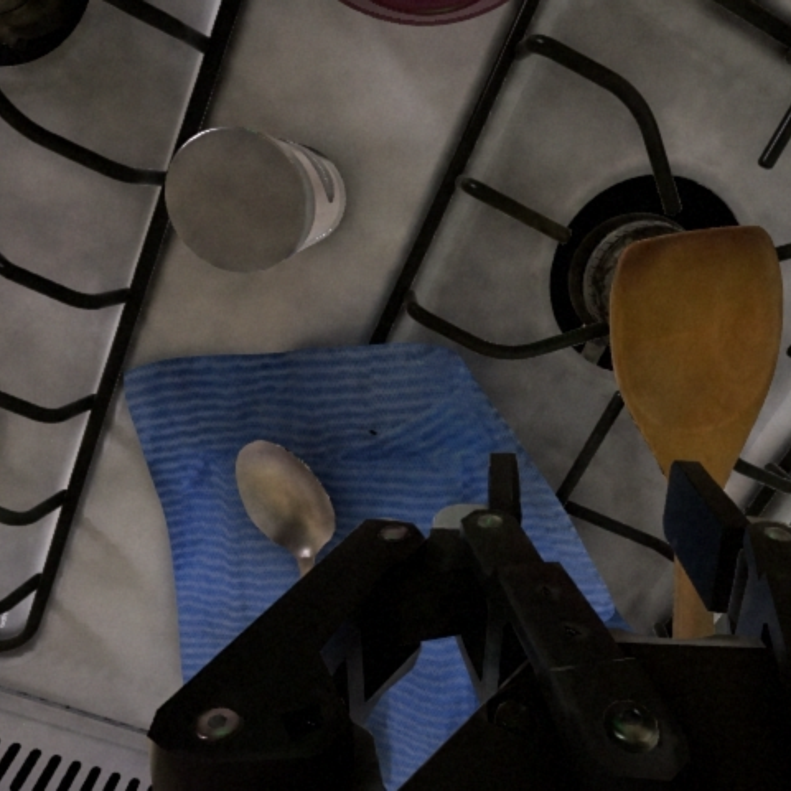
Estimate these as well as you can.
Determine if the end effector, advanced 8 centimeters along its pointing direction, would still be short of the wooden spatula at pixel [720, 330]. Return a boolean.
True
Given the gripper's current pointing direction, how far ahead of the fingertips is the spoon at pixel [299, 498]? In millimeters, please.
97 millimeters.
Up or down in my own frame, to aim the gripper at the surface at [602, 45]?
Up.
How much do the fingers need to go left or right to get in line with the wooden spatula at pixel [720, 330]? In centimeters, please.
Right: 7.2 centimeters.
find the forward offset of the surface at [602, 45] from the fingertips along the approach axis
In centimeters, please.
16.0 centimeters.
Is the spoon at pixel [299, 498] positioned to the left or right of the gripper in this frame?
Left.
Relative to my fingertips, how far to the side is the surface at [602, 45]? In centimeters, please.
Right: 2.4 centimeters.
